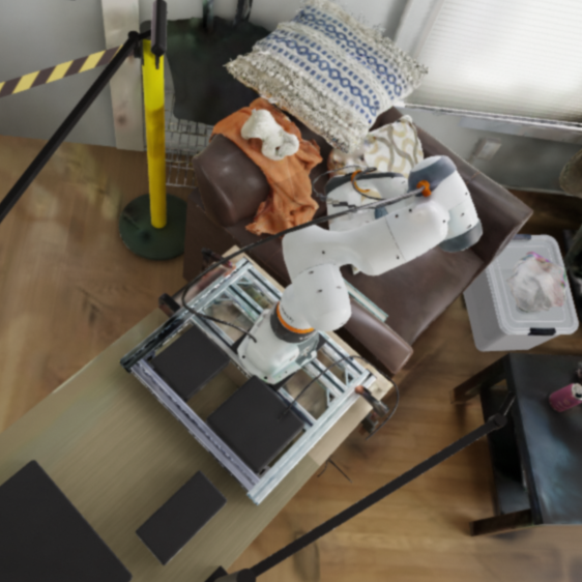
Operator: Not the pixel distance, the real one: how far is the barrier post at column 161, row 238 from the crumpled plastic bag at column 529, row 275?
Robot: 1.49 m
Operator: Which object has the greater depth, the pink soda can at column 576, row 391 or the barrier post at column 161, row 238?
Robot: the barrier post
Operator: Does the camera see the crumpled plastic bag at column 529, row 275 from a shorter distance than the point at column 269, row 127?
Robot: no
